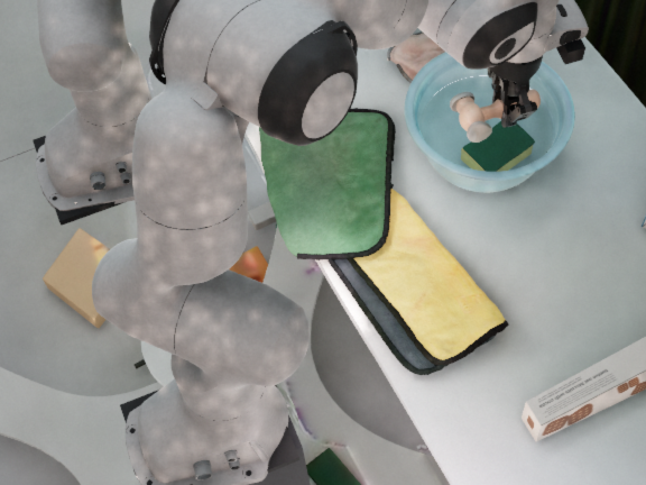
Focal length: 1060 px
From the lens, the mallet at pixel (461, 102) is about 153cm away.
Measured from the camera, the long white box at pixel (589, 391) is 142cm away.
The distance between the lens and the point at (214, 268) is 106cm.
Judging by eye, the point at (421, 47) is 178cm from the camera.
From where the picture was taken, the point at (550, 101) is about 165cm away.
Of the point at (485, 129) and the point at (224, 326), the camera is farther from the point at (485, 129).
The camera's distance to the point at (568, 152) comes out to 168cm.
The distance separating the long white box at pixel (589, 391) and the mallet at pixel (461, 102) is roughly 44cm.
